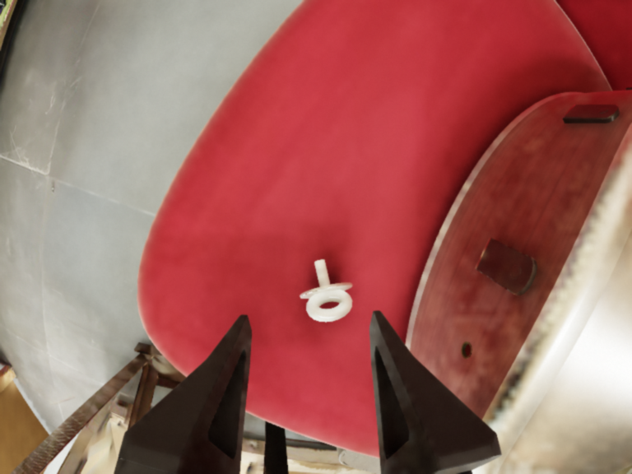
Between the point at [336, 66] and the dark brown frame stand at pixel [162, 367], the nearer to the camera turns out to be the point at [336, 66].
Between the point at [625, 304] and the small off-white ring peg at pixel [336, 290], the nearer to the camera turns out to be the point at [625, 304].
Between the point at [538, 108] and the point at [197, 128], the nearer to the camera turns out to be the point at [538, 108].
Between the point at [82, 19] and the point at [620, 174], the nearer to the camera turns out to be the point at [620, 174].
From where the picture was taken, the point at [382, 336] is about 11 centimeters away.
